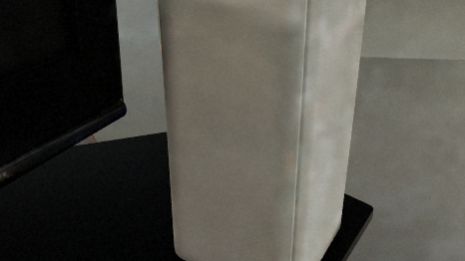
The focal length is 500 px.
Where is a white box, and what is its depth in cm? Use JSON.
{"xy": [237, 57], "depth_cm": 26.2}
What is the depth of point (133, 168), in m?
0.47
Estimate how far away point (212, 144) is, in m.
0.29
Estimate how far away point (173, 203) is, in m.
0.34
